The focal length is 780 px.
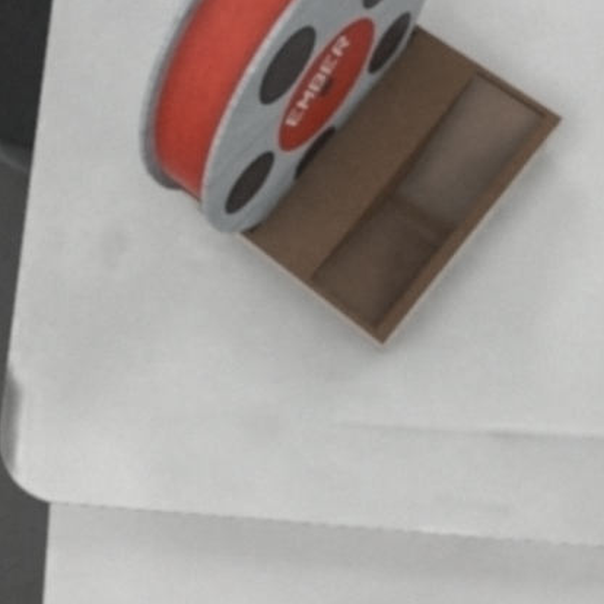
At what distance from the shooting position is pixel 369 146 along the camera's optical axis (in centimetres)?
41.5

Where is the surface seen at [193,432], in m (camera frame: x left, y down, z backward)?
(0.062, 0.074, -0.445)

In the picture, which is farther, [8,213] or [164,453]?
[8,213]

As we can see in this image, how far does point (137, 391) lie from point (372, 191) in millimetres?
177

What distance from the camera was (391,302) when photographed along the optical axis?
0.413 meters

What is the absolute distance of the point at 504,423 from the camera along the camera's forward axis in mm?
430

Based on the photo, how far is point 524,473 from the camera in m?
0.425

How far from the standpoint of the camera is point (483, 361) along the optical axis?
0.437 metres

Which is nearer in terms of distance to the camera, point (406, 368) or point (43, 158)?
point (406, 368)

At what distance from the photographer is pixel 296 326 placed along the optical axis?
1.475 ft

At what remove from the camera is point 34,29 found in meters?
0.983

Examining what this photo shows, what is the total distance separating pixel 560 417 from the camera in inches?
16.87

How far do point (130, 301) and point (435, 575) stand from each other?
9.35 inches

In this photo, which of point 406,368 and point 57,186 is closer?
point 406,368

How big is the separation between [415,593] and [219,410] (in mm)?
154

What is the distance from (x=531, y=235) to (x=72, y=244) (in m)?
0.270

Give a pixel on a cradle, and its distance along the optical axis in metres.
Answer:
(359, 232), 0.434 metres

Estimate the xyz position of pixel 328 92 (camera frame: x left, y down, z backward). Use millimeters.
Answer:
(-13, -100, -372)
